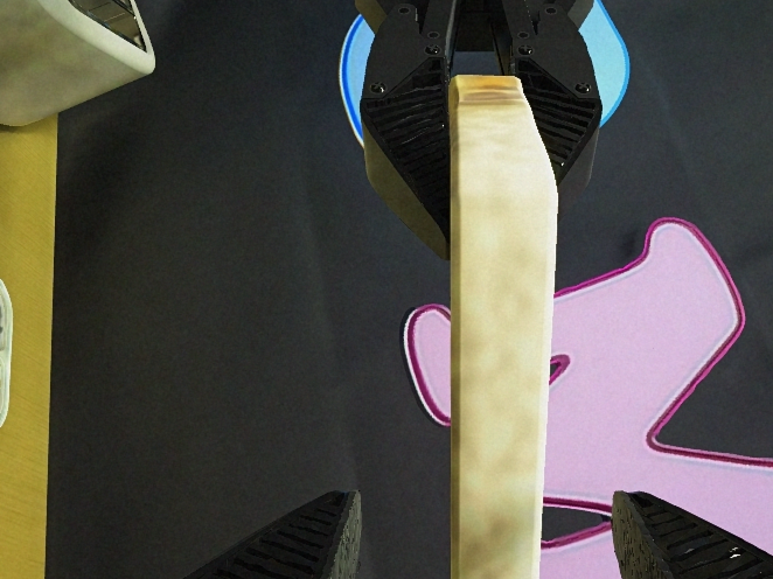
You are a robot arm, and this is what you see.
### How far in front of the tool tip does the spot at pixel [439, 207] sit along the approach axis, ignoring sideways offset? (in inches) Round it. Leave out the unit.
3

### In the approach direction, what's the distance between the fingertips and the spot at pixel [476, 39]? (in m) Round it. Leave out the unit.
0.20

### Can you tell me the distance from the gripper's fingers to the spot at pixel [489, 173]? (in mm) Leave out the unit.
62

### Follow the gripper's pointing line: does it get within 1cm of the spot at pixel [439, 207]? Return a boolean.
False

